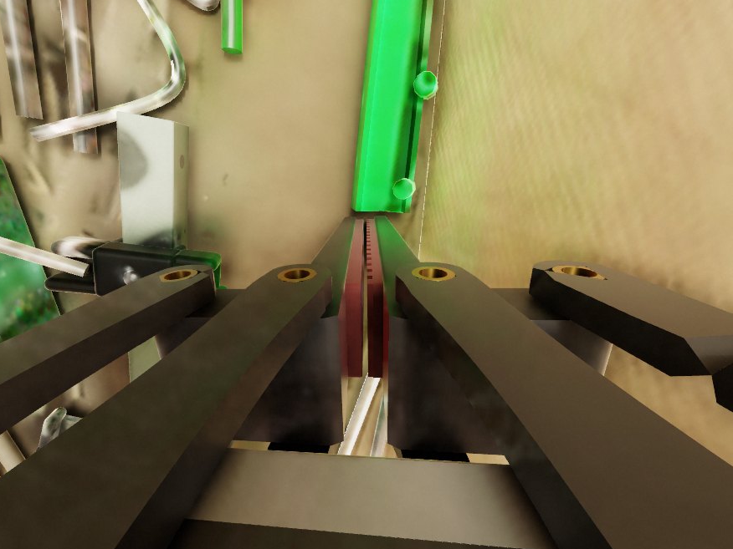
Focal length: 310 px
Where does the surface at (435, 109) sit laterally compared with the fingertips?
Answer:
right: 2.5 centimetres
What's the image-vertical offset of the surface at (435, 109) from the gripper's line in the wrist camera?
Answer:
up: 5.1 centimetres
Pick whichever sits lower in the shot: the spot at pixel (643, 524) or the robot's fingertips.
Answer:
the spot at pixel (643, 524)
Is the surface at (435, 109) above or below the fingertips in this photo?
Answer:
above
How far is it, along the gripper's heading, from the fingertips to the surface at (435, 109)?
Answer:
1.3 centimetres
